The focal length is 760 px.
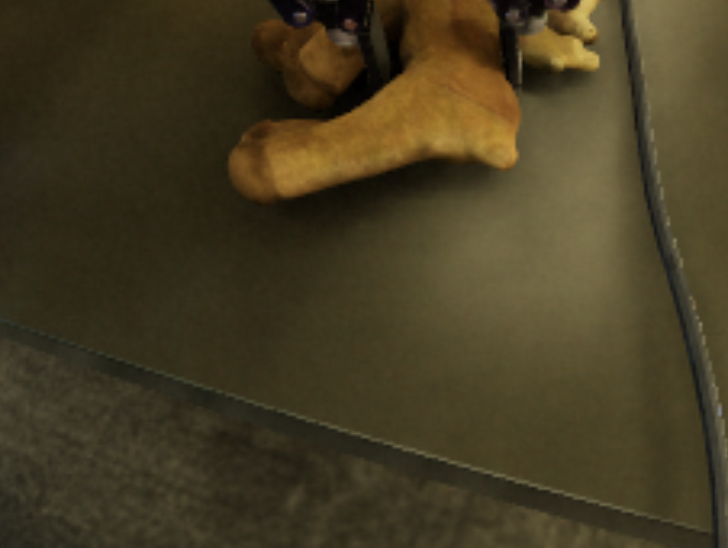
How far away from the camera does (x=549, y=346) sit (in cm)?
27.8

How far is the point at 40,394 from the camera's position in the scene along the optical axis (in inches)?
46.69

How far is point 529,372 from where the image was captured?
27.4 cm

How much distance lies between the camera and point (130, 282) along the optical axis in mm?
333

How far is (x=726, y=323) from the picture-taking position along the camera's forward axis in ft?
0.878

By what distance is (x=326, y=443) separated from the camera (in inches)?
11.73

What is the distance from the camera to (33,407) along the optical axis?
117.4 cm

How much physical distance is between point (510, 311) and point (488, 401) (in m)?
0.037

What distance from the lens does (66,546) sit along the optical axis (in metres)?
1.030

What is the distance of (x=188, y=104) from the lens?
1.276 feet

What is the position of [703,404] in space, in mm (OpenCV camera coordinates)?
(110, 40, 228)

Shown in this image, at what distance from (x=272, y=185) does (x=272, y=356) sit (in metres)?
0.068

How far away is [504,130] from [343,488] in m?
0.793

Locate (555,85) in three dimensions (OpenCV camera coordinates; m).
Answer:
(0.092, -0.086, 0.344)

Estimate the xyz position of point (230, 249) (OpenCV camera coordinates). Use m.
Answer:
(-0.059, -0.011, 0.331)
